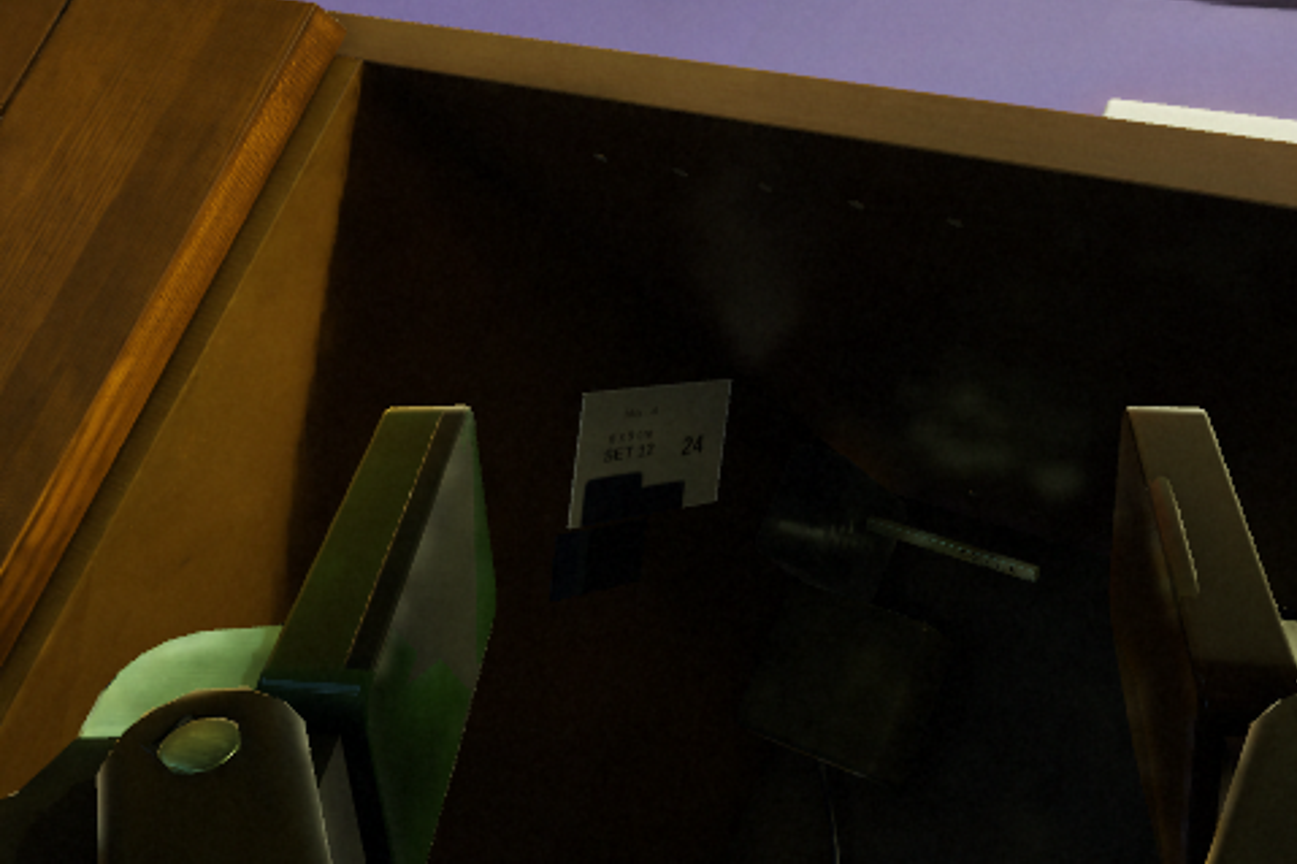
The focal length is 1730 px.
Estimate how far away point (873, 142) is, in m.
0.43
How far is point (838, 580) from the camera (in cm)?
75.9
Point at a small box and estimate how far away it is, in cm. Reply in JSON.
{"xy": [867, 662], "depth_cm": 74.5}
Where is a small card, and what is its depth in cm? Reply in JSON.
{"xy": [680, 426], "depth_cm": 69.5}
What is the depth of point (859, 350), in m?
0.61
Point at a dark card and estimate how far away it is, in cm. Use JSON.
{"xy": [605, 548], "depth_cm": 67.0}
